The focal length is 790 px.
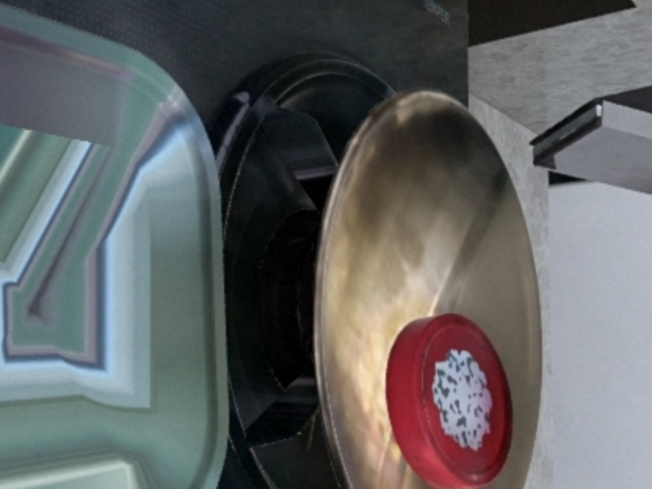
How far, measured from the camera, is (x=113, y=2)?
250 millimetres

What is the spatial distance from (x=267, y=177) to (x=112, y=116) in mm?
187

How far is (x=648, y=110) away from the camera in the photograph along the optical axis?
0.608 feet

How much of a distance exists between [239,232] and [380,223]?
6.4 cm

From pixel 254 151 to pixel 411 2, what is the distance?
152 mm

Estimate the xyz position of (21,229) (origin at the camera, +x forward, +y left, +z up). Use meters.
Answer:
(0.131, 0.050, 0.002)

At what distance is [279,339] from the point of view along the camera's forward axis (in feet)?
1.109

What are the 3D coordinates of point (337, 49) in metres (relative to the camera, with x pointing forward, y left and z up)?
(0.361, -0.005, 0.084)

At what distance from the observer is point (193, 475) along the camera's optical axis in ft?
0.520

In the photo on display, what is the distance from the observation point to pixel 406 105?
0.327 meters

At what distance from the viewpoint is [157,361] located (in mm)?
153

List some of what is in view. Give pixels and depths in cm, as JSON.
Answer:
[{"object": "bronze wok", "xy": [447, 177], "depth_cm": 37.9}]

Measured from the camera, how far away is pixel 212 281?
6.52 inches

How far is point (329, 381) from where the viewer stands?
286 mm
